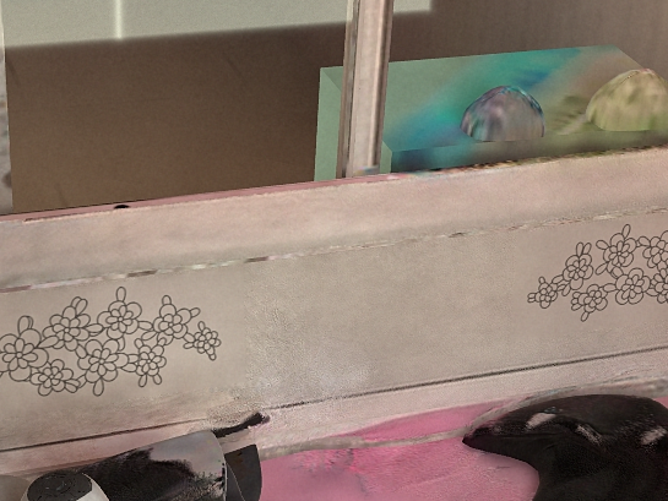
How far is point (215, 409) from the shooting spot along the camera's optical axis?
2.62m

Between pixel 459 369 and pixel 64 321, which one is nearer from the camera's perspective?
pixel 64 321

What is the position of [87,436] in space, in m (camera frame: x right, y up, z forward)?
(-0.419, -0.317, 2.558)

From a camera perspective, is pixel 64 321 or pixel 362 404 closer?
pixel 64 321

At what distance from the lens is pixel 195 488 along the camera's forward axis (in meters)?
2.21

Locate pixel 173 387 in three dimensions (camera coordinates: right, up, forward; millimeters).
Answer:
(-276, -236, 2581)

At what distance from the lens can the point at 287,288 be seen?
258.7 centimetres

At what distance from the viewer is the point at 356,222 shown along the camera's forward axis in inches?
102.40

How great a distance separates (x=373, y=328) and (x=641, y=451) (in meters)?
0.53

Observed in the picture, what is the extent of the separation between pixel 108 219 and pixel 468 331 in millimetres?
710

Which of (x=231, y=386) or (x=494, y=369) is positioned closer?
(x=231, y=386)

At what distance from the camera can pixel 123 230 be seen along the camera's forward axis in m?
2.46

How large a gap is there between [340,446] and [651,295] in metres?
0.66

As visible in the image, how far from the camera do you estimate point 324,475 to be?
2.65 m

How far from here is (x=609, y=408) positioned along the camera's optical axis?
2.81 meters

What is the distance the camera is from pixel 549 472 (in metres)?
2.67

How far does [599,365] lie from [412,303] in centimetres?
43.6

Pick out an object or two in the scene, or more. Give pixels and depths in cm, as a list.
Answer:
- crumpled black garment [595,499]: 256.8 cm
